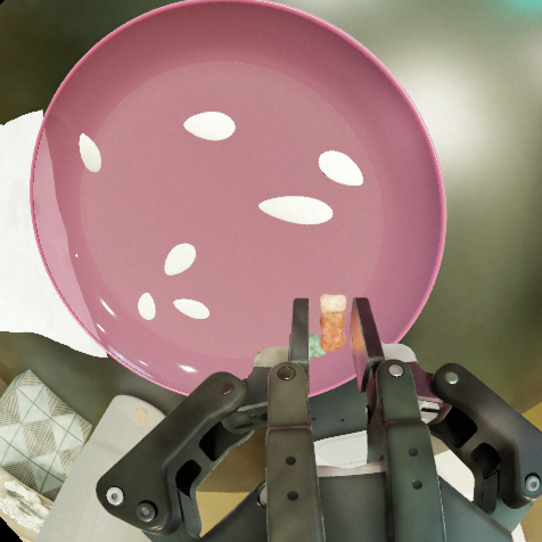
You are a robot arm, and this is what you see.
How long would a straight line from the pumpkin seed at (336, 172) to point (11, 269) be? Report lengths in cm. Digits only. 23.6
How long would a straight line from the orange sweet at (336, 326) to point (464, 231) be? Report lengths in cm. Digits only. 7.5
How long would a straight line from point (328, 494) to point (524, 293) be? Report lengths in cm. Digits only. 15.9
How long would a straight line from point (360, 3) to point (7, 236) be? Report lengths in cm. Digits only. 24.2
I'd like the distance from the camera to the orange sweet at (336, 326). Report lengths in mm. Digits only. 122
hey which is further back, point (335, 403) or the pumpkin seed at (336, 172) point (335, 403)
